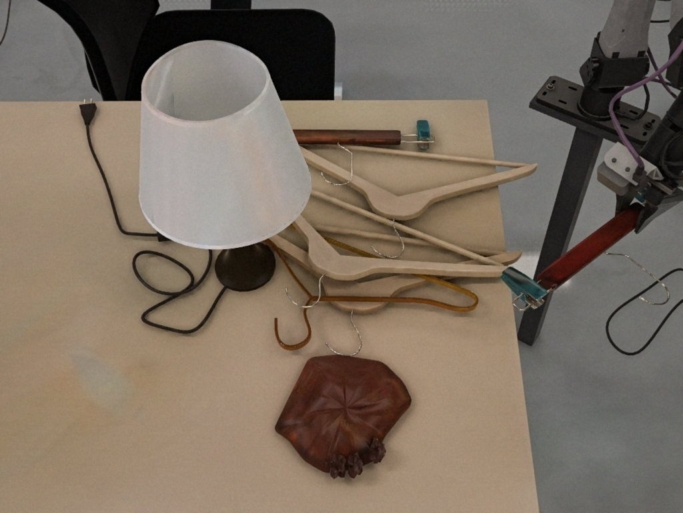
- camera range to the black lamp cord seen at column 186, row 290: 115.5 centimeters
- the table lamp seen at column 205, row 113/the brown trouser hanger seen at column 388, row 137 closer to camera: the table lamp
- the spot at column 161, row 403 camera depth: 105.8 centimeters
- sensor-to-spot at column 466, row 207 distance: 124.6 centimeters
